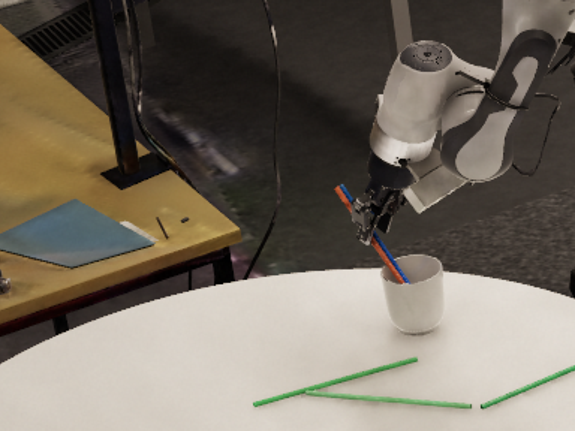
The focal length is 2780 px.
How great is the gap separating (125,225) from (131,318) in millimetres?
320

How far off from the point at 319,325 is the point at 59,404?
0.41 metres

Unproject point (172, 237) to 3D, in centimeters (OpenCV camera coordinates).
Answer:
(-18.5, 3.5, 449.6)

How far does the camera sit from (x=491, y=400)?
3887 millimetres

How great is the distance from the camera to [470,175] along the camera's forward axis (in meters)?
3.85

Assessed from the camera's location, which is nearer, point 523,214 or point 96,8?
point 96,8

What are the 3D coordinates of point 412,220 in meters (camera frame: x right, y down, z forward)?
(0.273, 0.011, 6.075)

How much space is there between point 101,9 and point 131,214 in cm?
34.2

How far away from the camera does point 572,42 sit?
422.7cm

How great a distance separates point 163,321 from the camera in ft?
13.94

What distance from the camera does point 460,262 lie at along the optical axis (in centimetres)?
586.9

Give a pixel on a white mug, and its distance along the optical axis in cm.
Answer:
(411, 310), 406.0 cm

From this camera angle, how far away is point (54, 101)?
507.2 cm

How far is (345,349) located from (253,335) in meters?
0.16

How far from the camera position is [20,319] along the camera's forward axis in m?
4.39

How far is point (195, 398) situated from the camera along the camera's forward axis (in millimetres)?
4023

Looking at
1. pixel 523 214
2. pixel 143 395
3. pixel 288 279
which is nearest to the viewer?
pixel 143 395

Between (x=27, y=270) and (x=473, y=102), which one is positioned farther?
(x=27, y=270)
